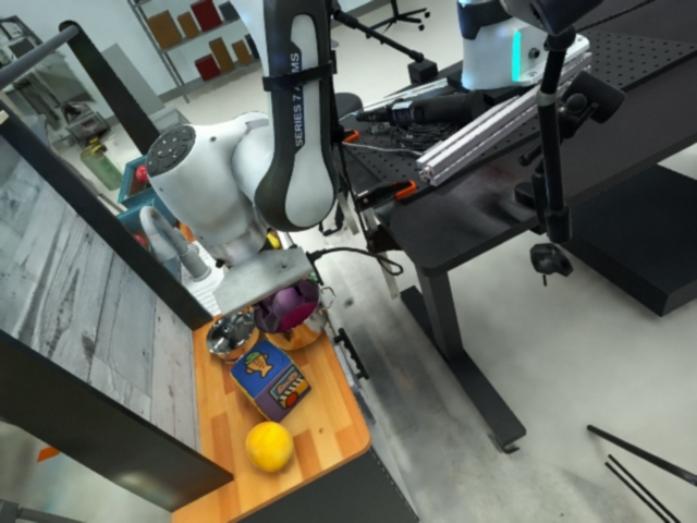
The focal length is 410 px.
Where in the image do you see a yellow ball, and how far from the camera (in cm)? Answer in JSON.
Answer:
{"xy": [266, 452], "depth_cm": 53.2}

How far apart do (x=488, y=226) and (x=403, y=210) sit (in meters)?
0.144

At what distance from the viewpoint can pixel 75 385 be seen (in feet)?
1.276

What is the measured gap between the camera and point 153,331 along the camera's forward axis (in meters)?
0.670

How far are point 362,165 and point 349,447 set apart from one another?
51.3 cm

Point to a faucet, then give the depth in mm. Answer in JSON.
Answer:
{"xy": [186, 251], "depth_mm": 904}

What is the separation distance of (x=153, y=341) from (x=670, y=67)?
0.997m

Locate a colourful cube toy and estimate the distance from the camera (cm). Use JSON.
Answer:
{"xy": [261, 365], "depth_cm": 58.9}

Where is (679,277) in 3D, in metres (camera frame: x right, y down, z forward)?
(0.863, 0.041, 1.060)

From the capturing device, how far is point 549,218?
0.445 m

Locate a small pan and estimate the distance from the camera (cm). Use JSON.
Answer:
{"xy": [246, 345], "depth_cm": 72.3}

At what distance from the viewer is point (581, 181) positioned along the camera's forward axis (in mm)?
583

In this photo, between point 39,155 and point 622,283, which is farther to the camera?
point 622,283

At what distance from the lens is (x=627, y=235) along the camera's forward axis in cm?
120.4

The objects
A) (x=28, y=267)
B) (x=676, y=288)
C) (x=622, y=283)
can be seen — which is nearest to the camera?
(x=28, y=267)

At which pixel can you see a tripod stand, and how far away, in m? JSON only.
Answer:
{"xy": [660, 461], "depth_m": 0.718}

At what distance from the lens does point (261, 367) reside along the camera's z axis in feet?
1.924

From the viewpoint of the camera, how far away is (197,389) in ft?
2.329

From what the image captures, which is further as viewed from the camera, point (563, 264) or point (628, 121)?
point (628, 121)

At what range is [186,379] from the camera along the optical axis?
0.701 metres

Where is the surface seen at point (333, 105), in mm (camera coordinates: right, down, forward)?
(-16, -167, 435)

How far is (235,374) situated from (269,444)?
116mm
